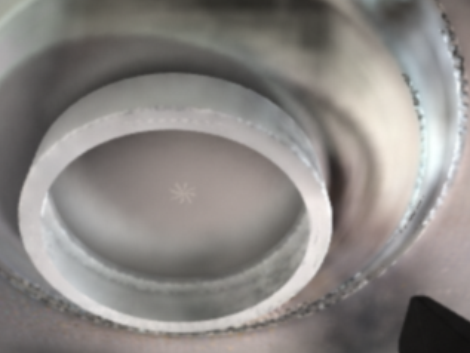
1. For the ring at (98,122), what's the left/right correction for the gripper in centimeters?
Left 1.6 centimeters
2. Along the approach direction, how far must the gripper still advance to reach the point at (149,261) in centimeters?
About 4.5 centimeters
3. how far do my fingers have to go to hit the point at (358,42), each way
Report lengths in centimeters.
Right 3.6 centimeters / up 4.7 centimeters / forward 3.3 centimeters
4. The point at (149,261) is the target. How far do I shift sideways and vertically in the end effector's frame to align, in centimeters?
Left 1.1 centimeters / down 2.0 centimeters
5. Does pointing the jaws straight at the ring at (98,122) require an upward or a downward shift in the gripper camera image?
Up
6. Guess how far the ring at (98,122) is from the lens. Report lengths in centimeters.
About 10.9 centimeters
